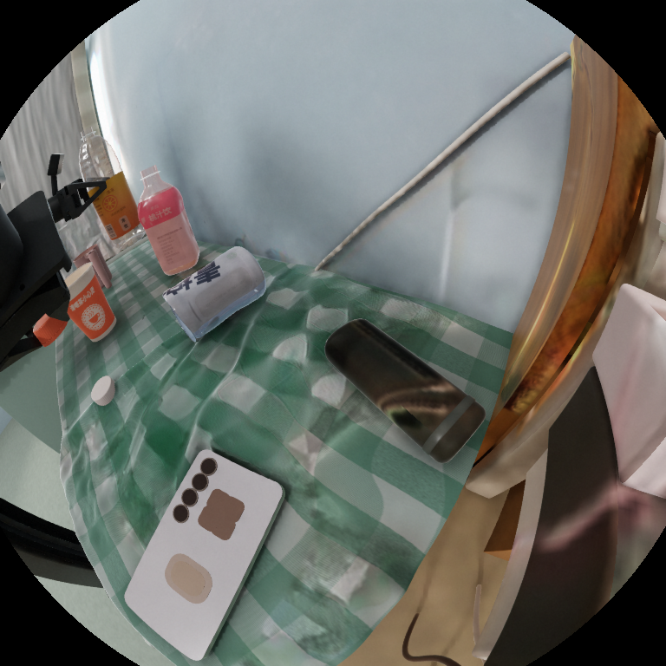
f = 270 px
Measured from the camera, the pink drink bottle seen at [173, 259] is 40 centimetres away.
Measured from the camera, the plastic cup seen at [231, 282] is 27 centimetres away.
Measured from the camera, the black cylinder is 15 centimetres away.
Measured from the camera, the white rectangular slab is 14 centimetres away.
Measured from the camera, the orange paper cup seen at [85, 310] is 27 centimetres away.
Measured from the camera, the clear bottle seen at [111, 214] is 35 centimetres away.
The real width of the black cylinder is roughly 5 centimetres.
